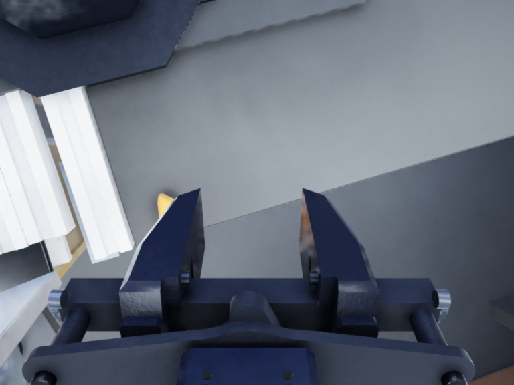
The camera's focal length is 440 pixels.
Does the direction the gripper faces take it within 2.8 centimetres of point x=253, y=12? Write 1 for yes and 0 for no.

0

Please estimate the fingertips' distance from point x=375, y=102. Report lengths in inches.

around 5.2 inches

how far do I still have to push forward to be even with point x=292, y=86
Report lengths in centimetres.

around 10.6 centimetres

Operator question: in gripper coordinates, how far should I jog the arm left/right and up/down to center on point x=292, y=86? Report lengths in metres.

right: 0.022 metres, up: 0.019 metres

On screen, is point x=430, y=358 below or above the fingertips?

below

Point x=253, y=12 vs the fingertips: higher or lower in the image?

higher

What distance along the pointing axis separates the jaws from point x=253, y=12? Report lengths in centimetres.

around 11.0 centimetres

